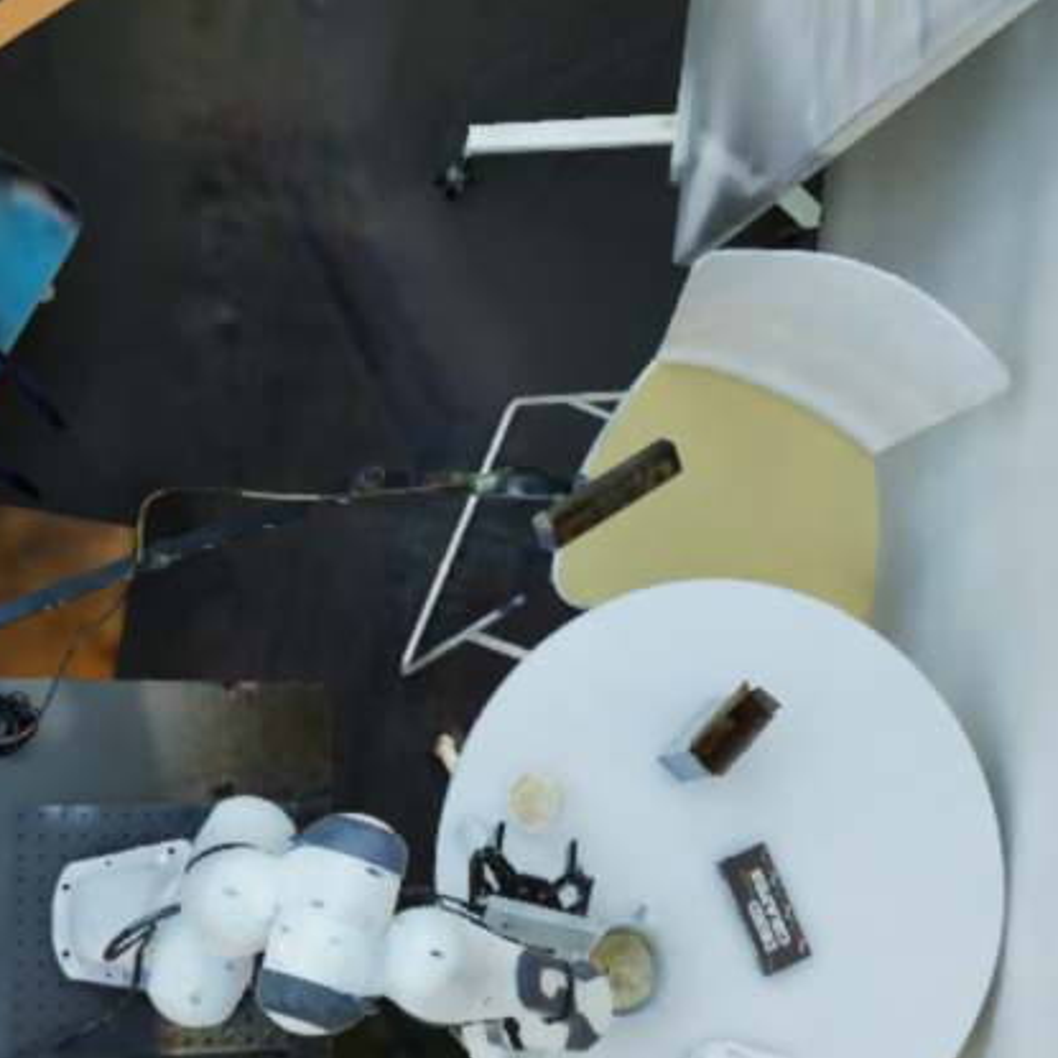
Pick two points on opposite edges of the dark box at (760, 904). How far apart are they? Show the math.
Real size ≈ 15.5 cm
Opposite edges: (738, 851), (787, 965)
Size in pixels = √((787 - 738)² + (965 - 851)²) = 124 px
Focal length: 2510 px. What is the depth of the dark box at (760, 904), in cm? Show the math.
Depth = focal length × real size / size in pixels = 2510 × 15.5 / 124 = 313.8 cm
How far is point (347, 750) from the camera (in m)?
4.114
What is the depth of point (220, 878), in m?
2.489
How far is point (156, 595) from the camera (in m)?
4.065
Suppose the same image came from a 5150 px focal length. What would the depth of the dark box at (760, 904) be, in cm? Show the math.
Depth = focal length × real size / size in pixels = 5150 × 15.5 / 124 = 643.8 cm
